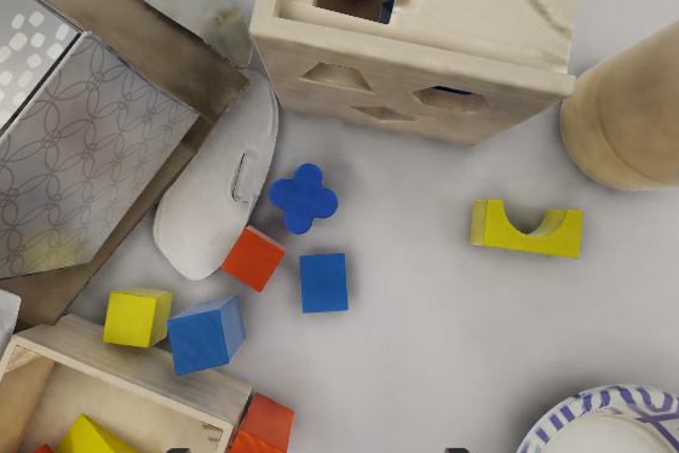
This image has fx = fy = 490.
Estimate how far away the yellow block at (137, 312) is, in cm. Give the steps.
Physical size ~ 3.6 cm
Endpoints: (133, 346), (141, 288)
Size in the image = sqrt((141 - 133)**2 + (346 - 288)**2) = 59 px
Distance = focal length * physical size / size in the image = 490 * 3.6 / 59 = 29.9 cm
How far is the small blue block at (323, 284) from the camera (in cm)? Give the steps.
Physical size ~ 3.6 cm
Endpoints: (322, 254), (325, 312)
Size in the image = sqrt((325 - 322)**2 + (312 - 254)**2) = 58 px
Distance = focal length * physical size / size in the image = 490 * 3.6 / 58 = 30.4 cm
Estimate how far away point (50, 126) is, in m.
0.176
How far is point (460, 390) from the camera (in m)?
0.324
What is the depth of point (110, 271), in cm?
33.4
